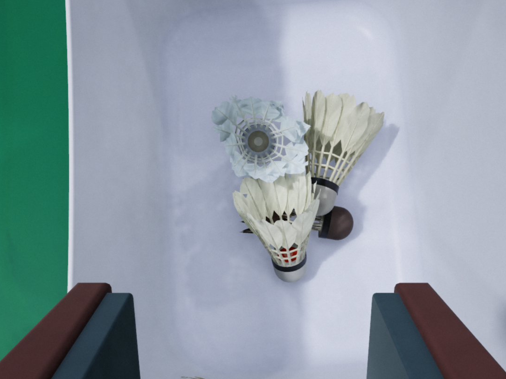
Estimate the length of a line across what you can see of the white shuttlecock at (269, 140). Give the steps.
True span ~ 6.3 cm
Opposite edges: (217, 133), (307, 146)
Span in pixels = sqrt((307 - 217)**2 + (146 - 133)**2) = 91 px
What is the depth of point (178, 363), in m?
0.383
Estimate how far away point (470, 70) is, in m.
0.336
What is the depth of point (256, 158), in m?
0.420
